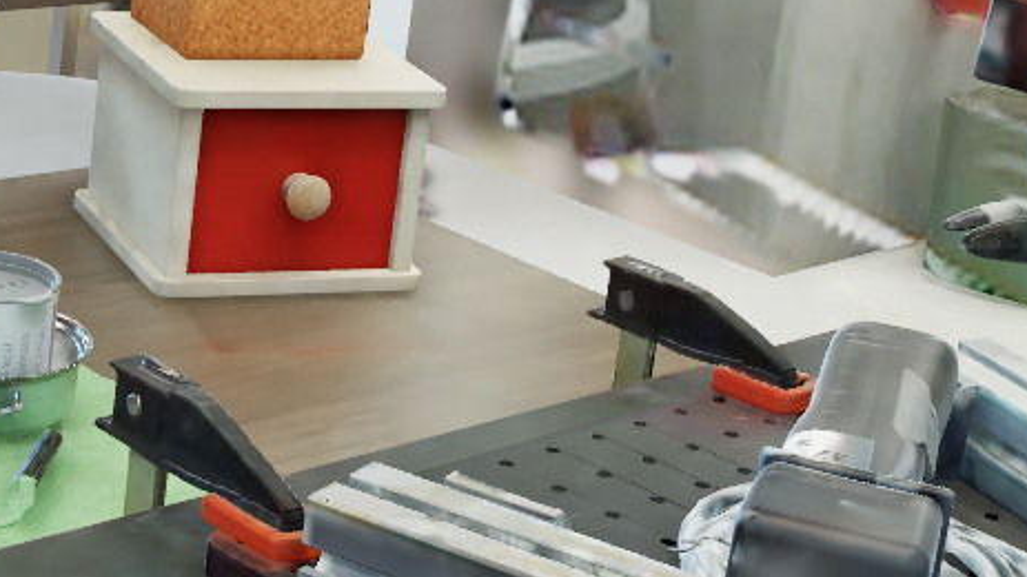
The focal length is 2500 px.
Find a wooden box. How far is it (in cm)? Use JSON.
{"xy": [171, 191], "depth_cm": 124.0}
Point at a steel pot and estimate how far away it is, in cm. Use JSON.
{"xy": [16, 402], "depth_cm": 101.8}
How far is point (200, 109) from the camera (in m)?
1.23
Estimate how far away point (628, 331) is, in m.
1.03
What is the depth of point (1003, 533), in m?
0.89
